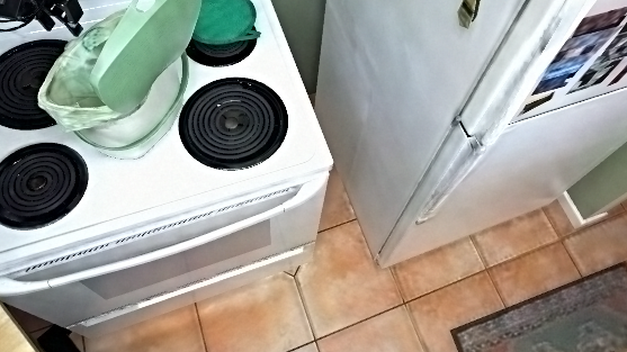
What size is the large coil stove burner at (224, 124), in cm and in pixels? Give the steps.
Actual size ≈ 18.8 cm
Edge pixels: (192, 139), (268, 104)
Apparent size = √((268 - 192)² + (139 - 104)²) = 84 px
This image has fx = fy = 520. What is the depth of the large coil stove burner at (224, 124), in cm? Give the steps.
Depth = focal length · actual size / apparent size = 520 · 18.8 / 84 = 116.4 cm
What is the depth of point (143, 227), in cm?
110.2
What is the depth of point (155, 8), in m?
0.807
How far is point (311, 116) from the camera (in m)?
1.236
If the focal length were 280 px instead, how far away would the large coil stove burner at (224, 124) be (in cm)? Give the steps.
Depth = focal length · actual size / apparent size = 280 · 18.8 / 84 = 62.7 cm
